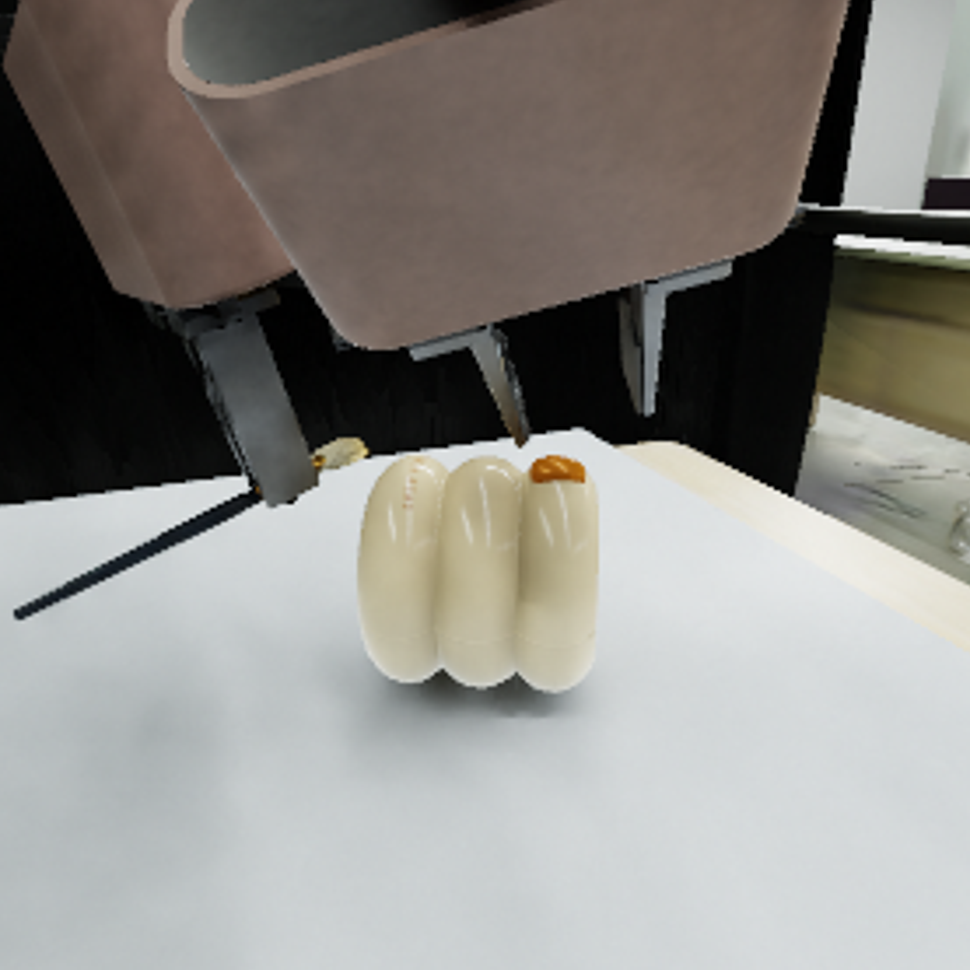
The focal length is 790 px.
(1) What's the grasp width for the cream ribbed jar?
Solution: About 97 millimeters across.
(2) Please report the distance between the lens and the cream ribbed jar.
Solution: Its depth is about 314 millimeters.
